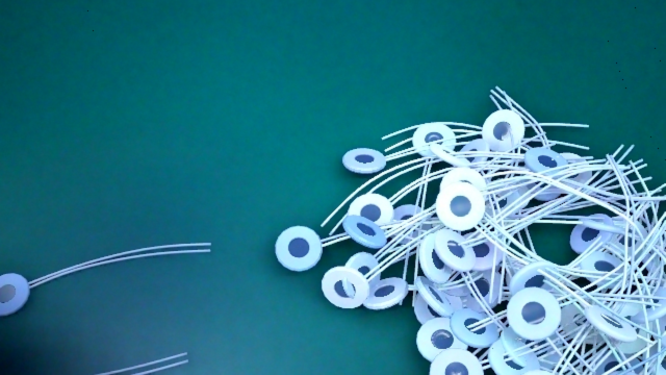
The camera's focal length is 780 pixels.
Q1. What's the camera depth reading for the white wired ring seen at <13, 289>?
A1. About 0.309 m.

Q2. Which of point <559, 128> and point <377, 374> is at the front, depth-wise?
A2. Point <377, 374>.

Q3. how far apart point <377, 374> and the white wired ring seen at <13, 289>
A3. About 0.148 m.

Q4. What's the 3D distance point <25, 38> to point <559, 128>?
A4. About 0.261 m.

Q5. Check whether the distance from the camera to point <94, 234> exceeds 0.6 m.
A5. No.

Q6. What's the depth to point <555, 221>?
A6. About 0.296 m.

